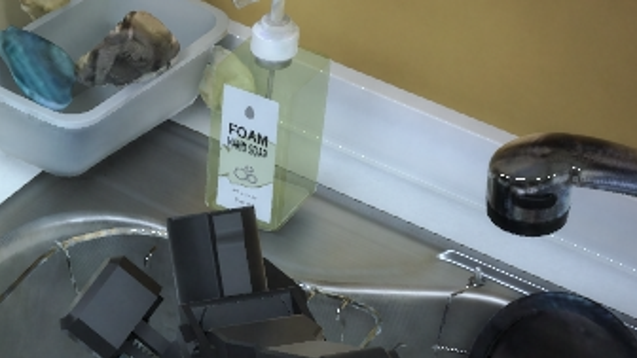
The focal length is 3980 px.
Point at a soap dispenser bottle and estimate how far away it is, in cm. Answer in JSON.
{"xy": [275, 135], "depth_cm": 292.5}
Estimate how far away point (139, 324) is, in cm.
259.1
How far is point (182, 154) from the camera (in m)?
3.069
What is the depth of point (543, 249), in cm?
297.5
